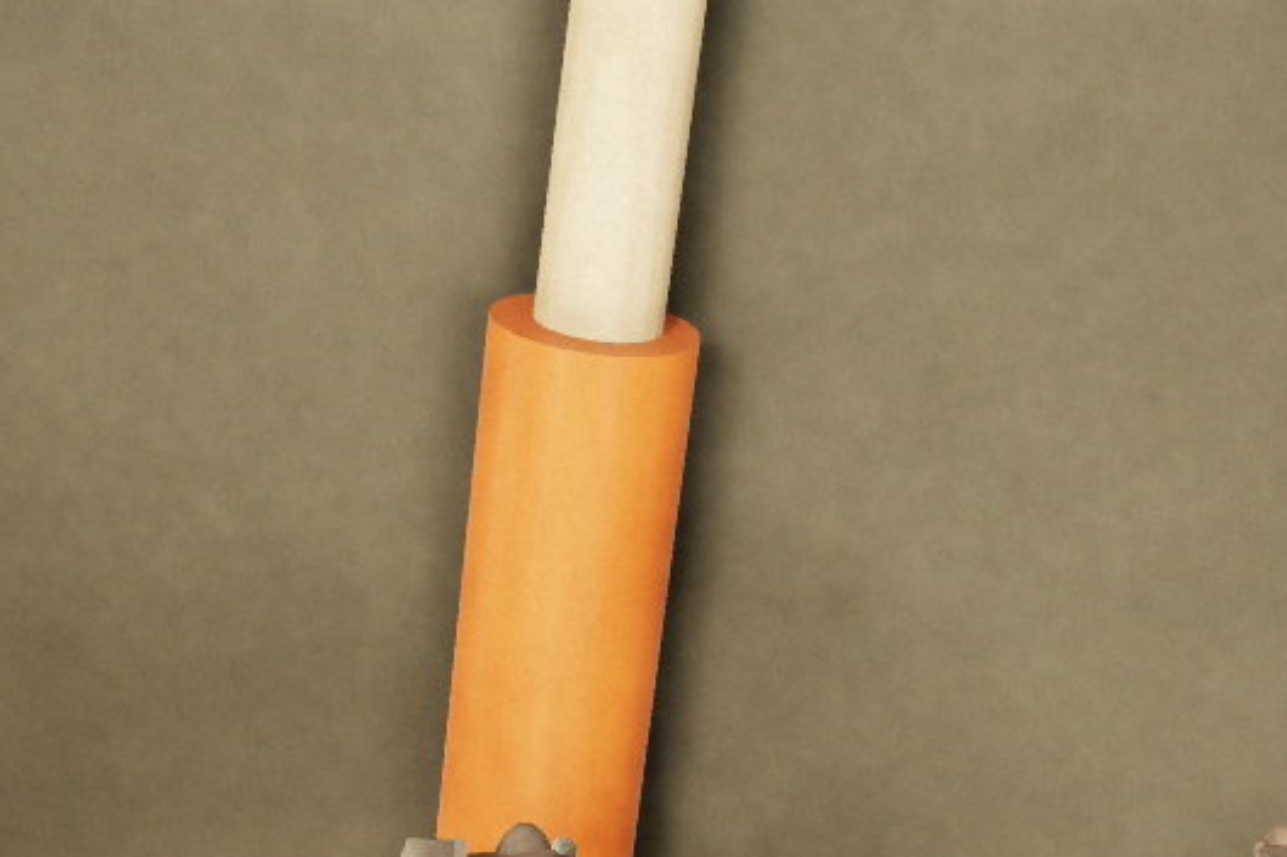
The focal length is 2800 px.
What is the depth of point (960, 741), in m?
0.29
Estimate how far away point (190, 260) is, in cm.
27.2
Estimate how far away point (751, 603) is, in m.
0.28
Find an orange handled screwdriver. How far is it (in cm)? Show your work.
Position in the image: (605, 542)
Endpoints: (469, 509), (674, 529)
Span in the image = sqrt((674 - 469)^2 + (529 - 509)^2) = 206 px
True span ≈ 1.9 cm
Depth = focal length * true span / span in the image = 2800 * 1.9 / 206 = 25.8 cm
